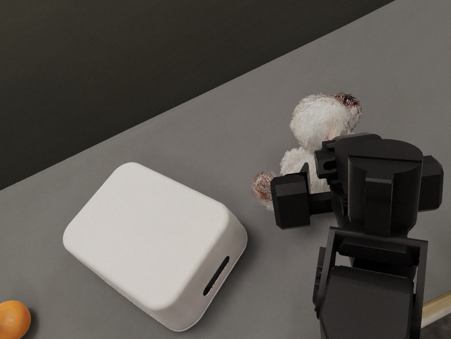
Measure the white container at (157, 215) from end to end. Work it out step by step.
Actual span: about 28.3 cm
Edges: (96, 192), (221, 286)
Span in the image = sqrt((221 - 96)^2 + (286 - 192)^2) = 156 px
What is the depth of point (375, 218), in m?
0.315
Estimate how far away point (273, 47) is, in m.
1.756
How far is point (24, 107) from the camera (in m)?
1.531
